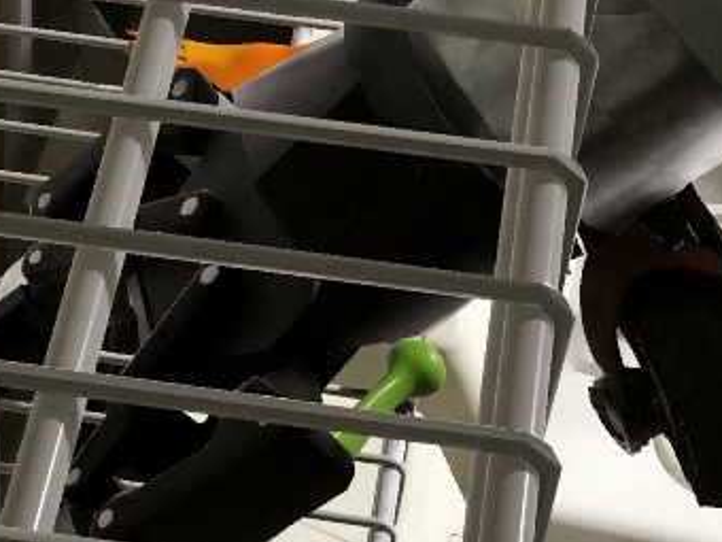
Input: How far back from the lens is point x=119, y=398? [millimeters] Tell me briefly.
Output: Estimated at 347 mm.
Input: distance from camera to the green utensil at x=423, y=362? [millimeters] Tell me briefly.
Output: 894 mm or so.
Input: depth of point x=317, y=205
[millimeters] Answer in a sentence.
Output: That's 706 mm.
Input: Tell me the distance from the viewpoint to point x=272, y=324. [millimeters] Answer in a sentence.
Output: The depth is 714 mm.
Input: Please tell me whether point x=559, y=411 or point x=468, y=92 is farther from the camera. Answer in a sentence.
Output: Point x=559, y=411 is the more distant one.
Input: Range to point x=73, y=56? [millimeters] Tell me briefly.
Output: 2596 mm from the camera.
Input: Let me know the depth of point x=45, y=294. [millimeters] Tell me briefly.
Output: About 784 mm from the camera.
